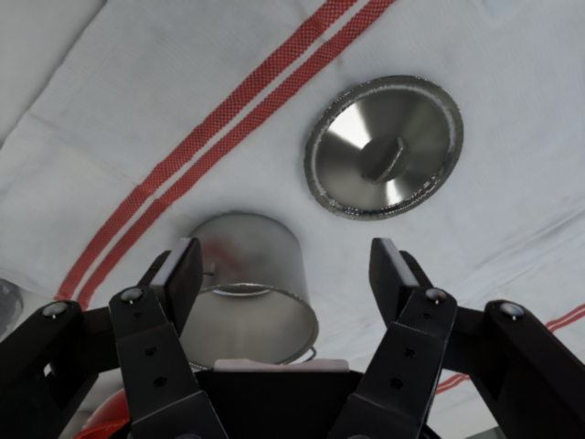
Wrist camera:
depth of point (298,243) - 24.7cm.
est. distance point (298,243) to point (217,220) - 6.0cm.
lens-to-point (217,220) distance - 22.6cm.
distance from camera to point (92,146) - 19.6cm.
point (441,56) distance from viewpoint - 18.3cm.
